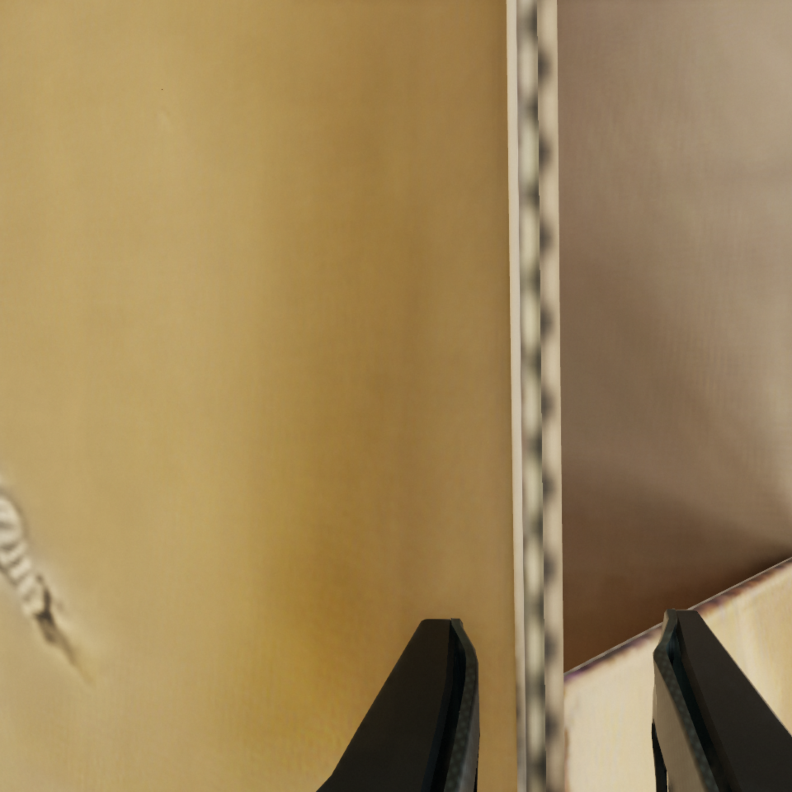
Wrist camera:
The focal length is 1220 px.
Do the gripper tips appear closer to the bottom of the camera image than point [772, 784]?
no
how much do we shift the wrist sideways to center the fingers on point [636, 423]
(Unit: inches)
0.8 inches to the right
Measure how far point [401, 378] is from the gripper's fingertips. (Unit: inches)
2.2 inches
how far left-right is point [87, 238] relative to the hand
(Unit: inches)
3.3 inches to the left
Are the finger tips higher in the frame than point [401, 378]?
no
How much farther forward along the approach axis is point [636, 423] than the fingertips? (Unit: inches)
5.6 inches
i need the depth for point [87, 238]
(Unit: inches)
8.6 inches
